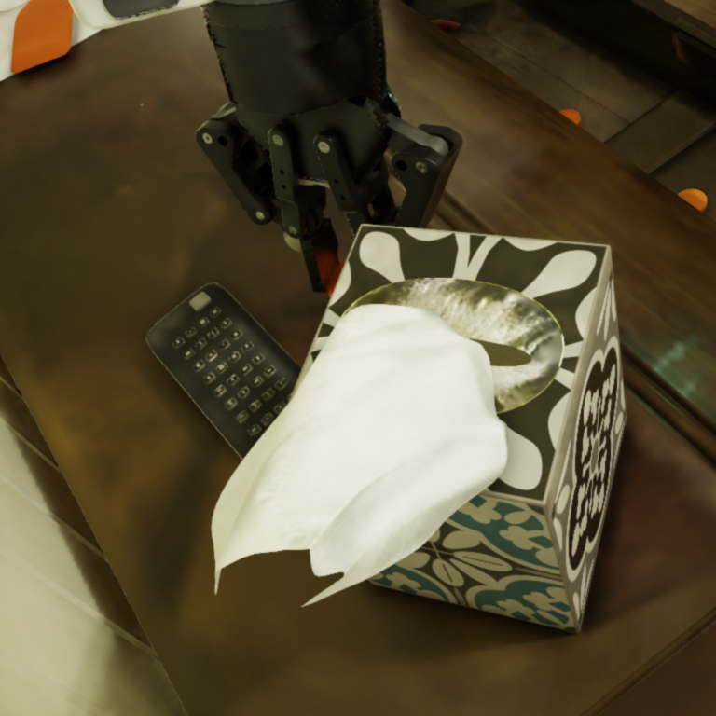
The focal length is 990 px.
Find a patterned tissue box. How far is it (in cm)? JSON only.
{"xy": [468, 442], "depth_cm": 33.1}
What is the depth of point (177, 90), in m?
0.733
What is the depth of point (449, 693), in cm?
43.5
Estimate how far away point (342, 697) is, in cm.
44.7
